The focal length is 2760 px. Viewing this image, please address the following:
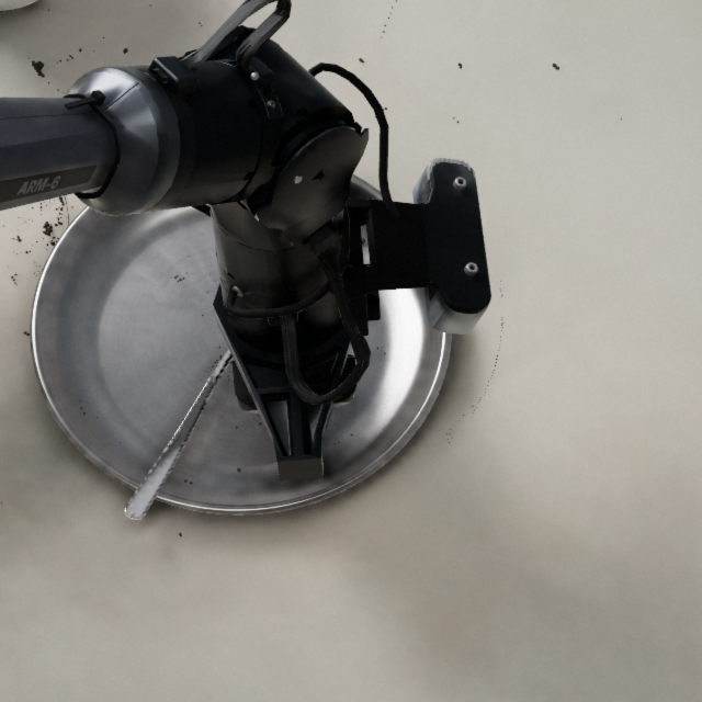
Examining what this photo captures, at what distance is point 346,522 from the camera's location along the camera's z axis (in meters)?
1.297

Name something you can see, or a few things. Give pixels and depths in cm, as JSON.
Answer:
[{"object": "shiny metal spoon", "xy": [161, 470], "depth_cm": 128.8}]

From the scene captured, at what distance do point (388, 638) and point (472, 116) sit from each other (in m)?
0.294

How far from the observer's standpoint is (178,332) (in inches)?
52.88

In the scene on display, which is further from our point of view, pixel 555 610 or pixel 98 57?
pixel 98 57

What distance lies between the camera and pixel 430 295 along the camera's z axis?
1222mm

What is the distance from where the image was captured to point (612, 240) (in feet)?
4.518

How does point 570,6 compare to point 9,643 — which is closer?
point 9,643

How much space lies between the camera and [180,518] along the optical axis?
1.296 meters

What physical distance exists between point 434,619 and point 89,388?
20.2cm

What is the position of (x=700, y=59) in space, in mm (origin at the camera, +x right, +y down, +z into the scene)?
(181, -151, 1433)

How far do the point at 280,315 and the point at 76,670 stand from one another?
201 mm

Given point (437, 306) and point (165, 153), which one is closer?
point (165, 153)

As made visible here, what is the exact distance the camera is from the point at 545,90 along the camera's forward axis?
1422mm

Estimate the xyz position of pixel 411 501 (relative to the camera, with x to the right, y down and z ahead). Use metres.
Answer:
(0.029, 0.071, 1.303)

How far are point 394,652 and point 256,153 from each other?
292mm

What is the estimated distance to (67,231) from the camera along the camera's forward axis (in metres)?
1.350

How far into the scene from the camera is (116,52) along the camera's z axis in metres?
1.429
